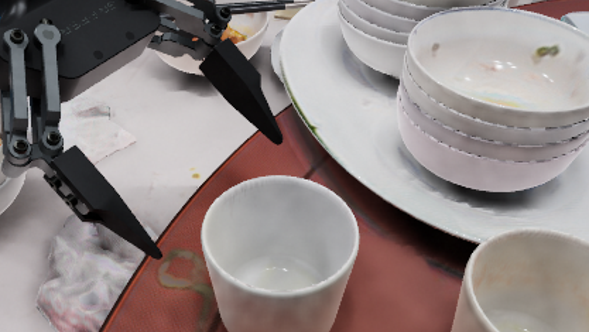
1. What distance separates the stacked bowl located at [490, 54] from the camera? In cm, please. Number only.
38.7
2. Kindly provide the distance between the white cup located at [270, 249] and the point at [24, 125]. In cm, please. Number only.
15.2
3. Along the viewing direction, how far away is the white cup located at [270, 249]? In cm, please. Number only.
31.7
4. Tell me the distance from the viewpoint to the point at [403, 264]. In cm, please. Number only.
33.7
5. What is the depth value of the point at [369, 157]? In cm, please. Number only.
36.8
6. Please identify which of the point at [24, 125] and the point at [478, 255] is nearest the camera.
point at [24, 125]
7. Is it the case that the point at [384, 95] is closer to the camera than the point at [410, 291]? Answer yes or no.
No
